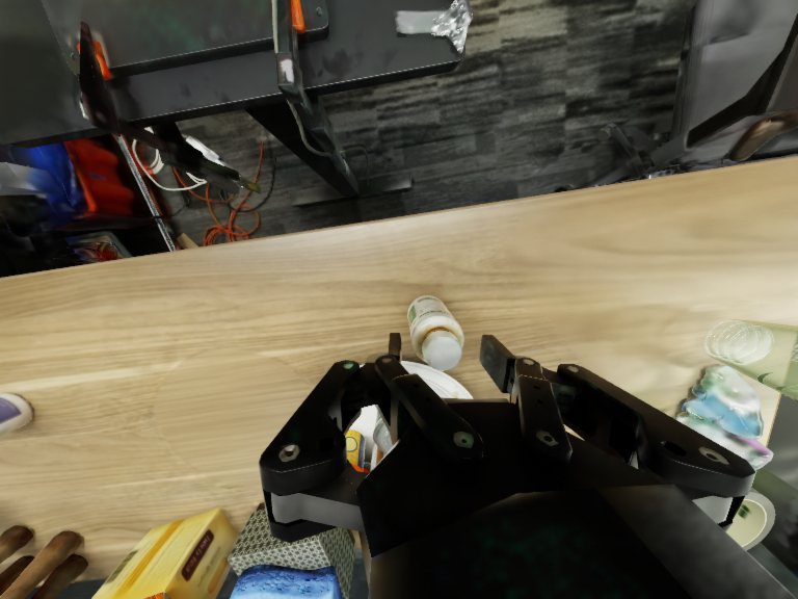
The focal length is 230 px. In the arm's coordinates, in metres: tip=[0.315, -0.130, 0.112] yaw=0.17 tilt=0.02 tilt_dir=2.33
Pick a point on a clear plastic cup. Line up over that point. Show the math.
Clear plastic cup: at (733, 338)
Where the gripper would land: (424, 309)
Error right in the image ≈ 0.319 m
Error up in the image ≈ -0.016 m
Image right, in the arm's axes = (cos(yaw), sin(yaw)) = (cos(0.17), sin(0.17)) = (0.986, 0.169)
Image up, in the arm's axes = (-sin(yaw), cos(yaw)) = (-0.169, 0.986)
Move = error right × image right + error up × image up = 0.319 × (0.986, 0.169) + (-0.016) × (-0.169, 0.986) = (0.317, 0.038) m
Target = tip + move = (0.315, -0.130) + (0.317, 0.038) = (0.632, -0.092) m
Distance to move = √(0.317² + 0.038²) = 0.319 m
Already lined up (within 0.02 m)? 0.319 ≥ 0.02, so no
